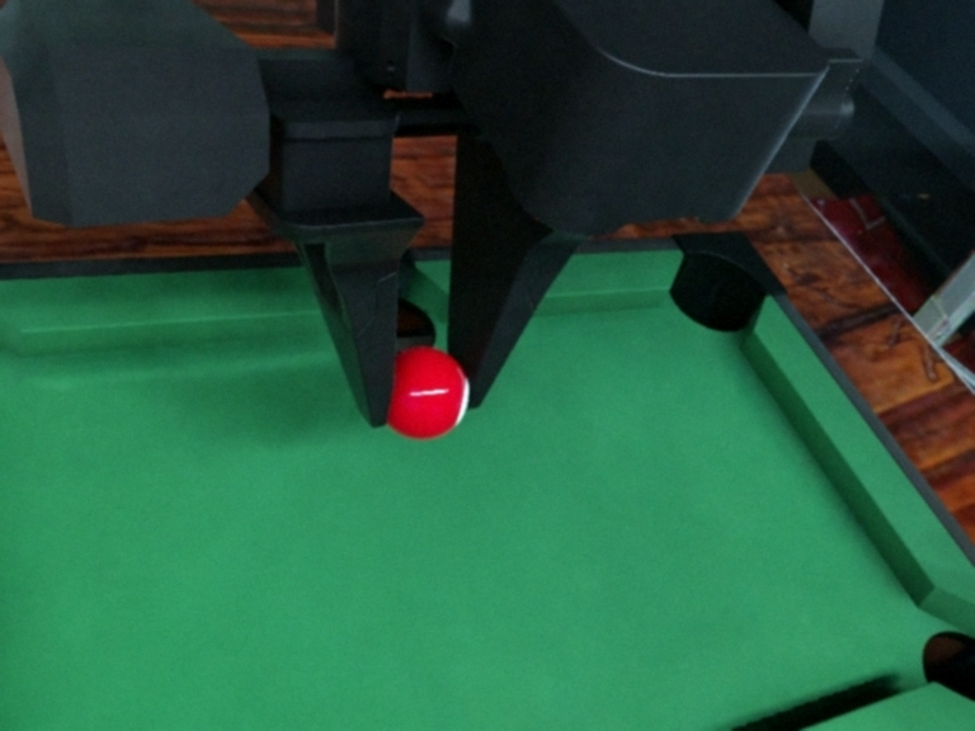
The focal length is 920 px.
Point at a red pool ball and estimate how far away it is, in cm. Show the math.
Pixel: (432, 377)
Edge pixels: (423, 440), (435, 349)
Size in pixels = sqrt((435 - 423)**2 + (440 - 349)**2) = 92 px
Actual size ~ 2.4 cm
Depth = focal length * actual size / size in pixels = 920 * 2.4 / 92 = 24.0 cm
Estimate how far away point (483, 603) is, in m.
0.269
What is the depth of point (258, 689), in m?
0.234
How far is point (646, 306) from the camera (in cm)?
38.2
